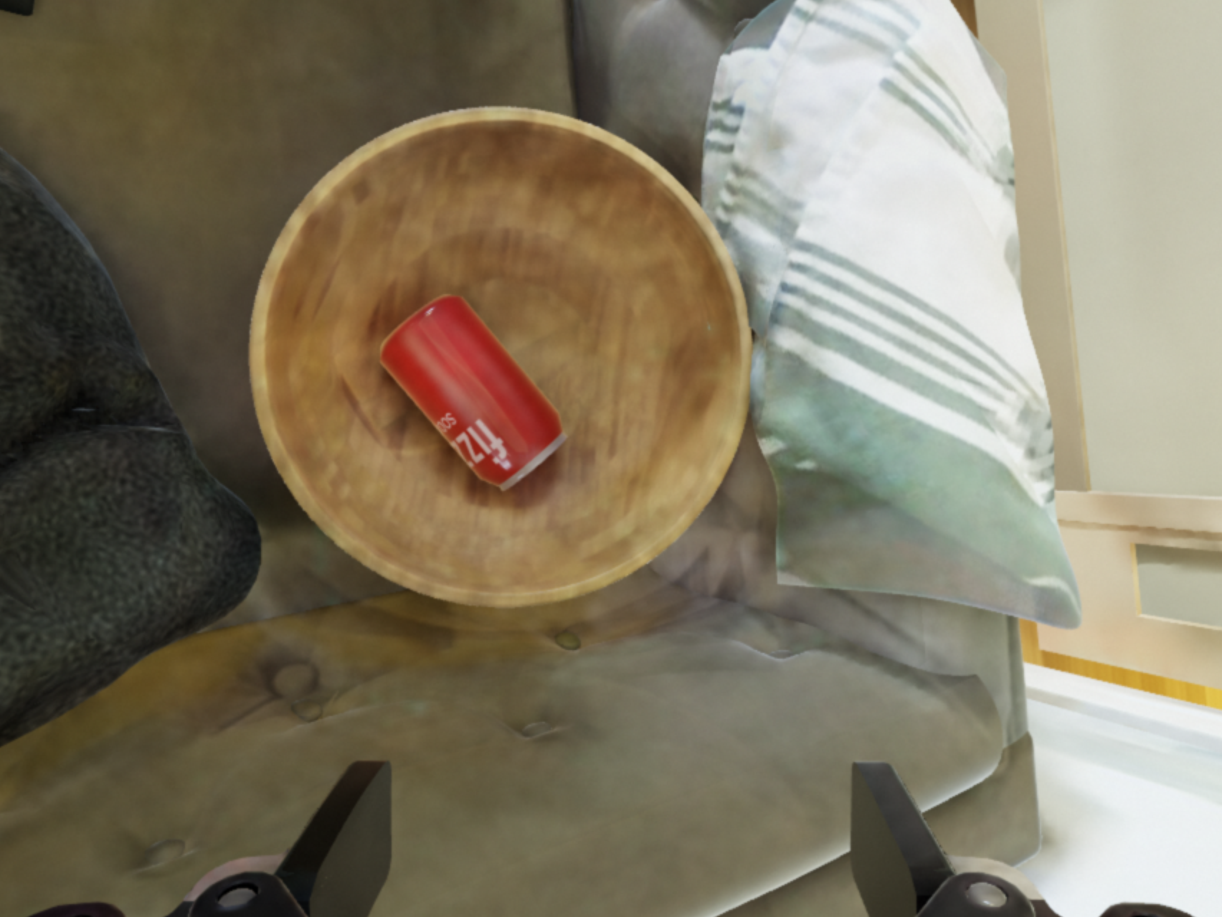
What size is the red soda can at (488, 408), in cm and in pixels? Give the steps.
Physical span: about 11.9 cm
Edge pixels: (410, 317), (537, 465)
Apparent span = sqrt((537 - 410)^2 + (465 - 317)^2) = 195 px
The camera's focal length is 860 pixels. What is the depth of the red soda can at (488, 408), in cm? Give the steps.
Distance from the camera = focal length * physical span / apparent span = 860 * 11.9 / 195 = 52.5 cm
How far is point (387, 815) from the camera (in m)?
0.16
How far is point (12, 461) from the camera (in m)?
0.40
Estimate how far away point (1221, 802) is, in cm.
58.5
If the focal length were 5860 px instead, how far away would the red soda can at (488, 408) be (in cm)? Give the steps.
Distance from the camera = focal length * physical span / apparent span = 5860 * 11.9 / 195 = 357.6 cm
